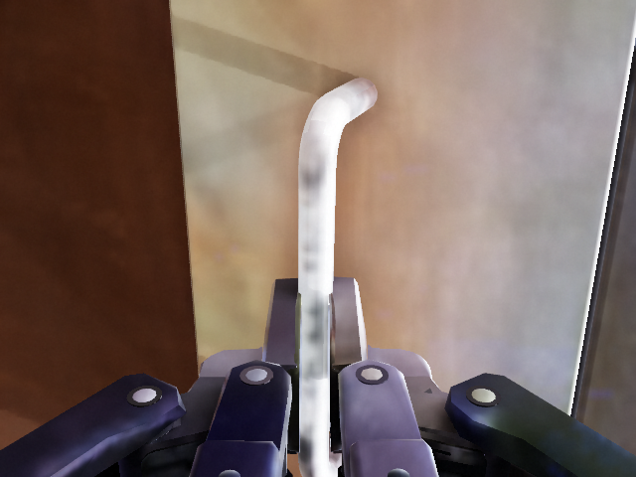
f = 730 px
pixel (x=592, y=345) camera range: 26 cm
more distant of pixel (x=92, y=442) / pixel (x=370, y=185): pixel (x=370, y=185)
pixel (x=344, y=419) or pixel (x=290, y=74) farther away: pixel (x=290, y=74)
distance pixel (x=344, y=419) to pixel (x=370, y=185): 8 cm
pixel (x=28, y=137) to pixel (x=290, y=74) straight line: 21 cm
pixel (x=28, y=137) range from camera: 34 cm
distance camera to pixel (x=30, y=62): 32 cm
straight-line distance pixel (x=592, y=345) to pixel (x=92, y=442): 20 cm
